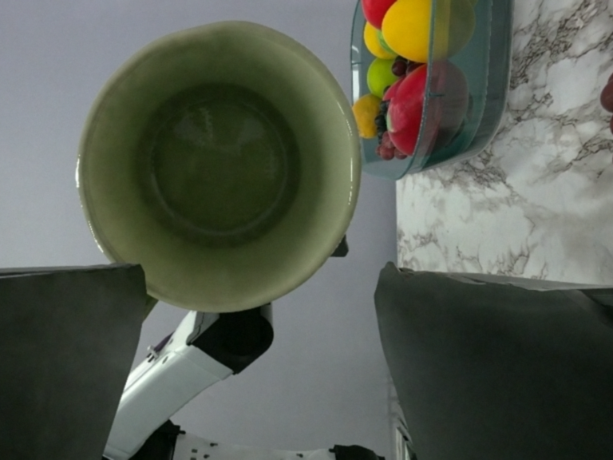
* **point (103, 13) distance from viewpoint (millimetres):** 812
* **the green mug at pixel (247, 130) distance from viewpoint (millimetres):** 200
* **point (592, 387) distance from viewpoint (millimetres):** 41
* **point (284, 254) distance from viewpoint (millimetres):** 164
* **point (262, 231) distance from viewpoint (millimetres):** 206
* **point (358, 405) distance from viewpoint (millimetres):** 845
